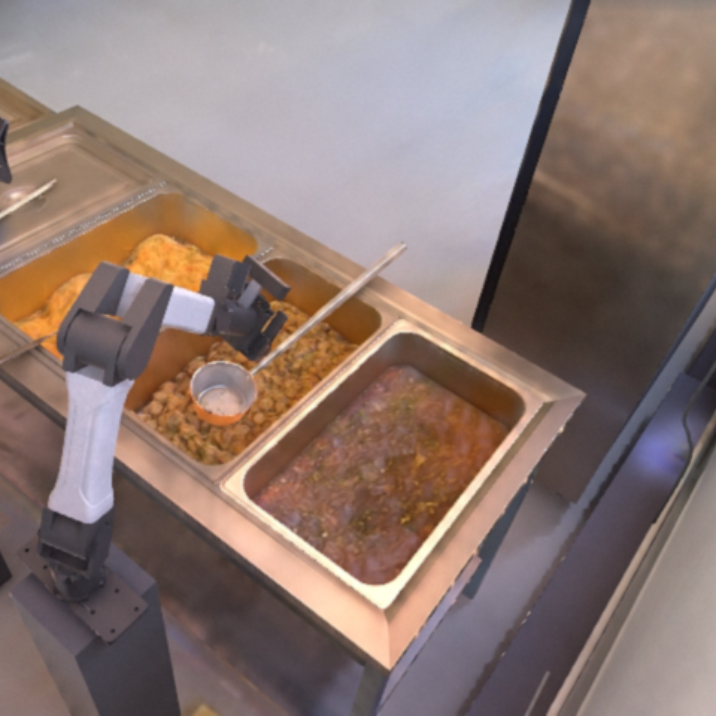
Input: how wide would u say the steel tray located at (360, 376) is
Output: 0.33 m
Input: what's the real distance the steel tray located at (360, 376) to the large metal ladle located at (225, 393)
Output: 0.28 m
